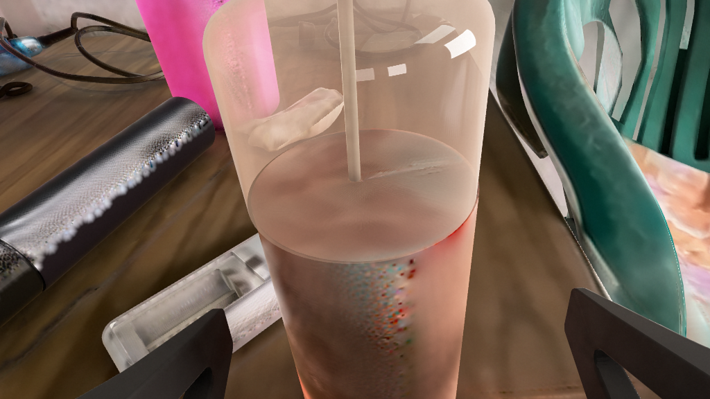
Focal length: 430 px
TCP to pixel <574, 191> along tool axis	12.7 cm.
TCP to the hair straightener cord at <120, 28> along tool axis	36.3 cm.
TCP to pixel <238, 310> along tool axis	4.0 cm.
